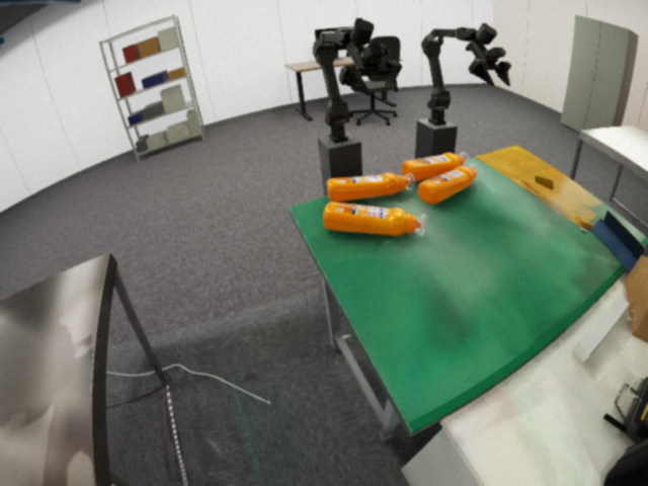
- State how much farther from the camera the yellow sheet seen at (541, 182) is than pixel (544, 383).
A. 26.7 cm
B. 42.1 cm
- B
- State how much farther from the camera pixel (365, 411) is than the orange bottle seen at (379, 220).
A. 32.1 cm
B. 18.9 cm
- A
- State how much farther from the camera the dark blue folded stand seen at (627, 249) is than pixel (631, 407).
A. 43.5 cm
B. 21.2 cm
C. 30.4 cm
- C
- Judge whether pixel (319, 479) lies more than 70 cm away from the camera.
A. Yes
B. No
- A
- Camera distance of pixel (26, 329)?
A. 65.4 cm
B. 32.2 cm
- A
- What depth does the camera see pixel (618, 247) at?
A. 70.2 cm
B. 32.0 cm
- A
- Between pixel (544, 383) and pixel (30, 340), what's the distance?
A. 140.0 cm
B. 290.7 cm
- A
- What's the distance to pixel (30, 340) from the camera position?
A. 62.2 cm
B. 16.1 cm
C. 31.7 cm
- A
